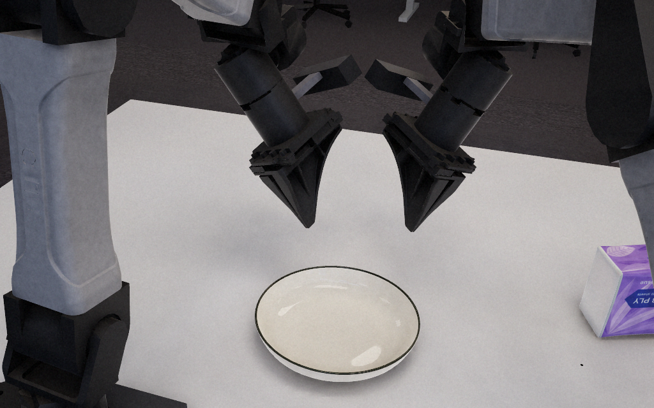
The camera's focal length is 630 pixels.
Q: How far back from the lens is the spot at 128,373?
A: Roughly 645 mm
Q: Would you say the spot at 594,208 or the white plate at 299,327 is farther from the camera?
A: The spot at 594,208
Q: distance camera the spot at 398,252
A: Roughly 865 mm
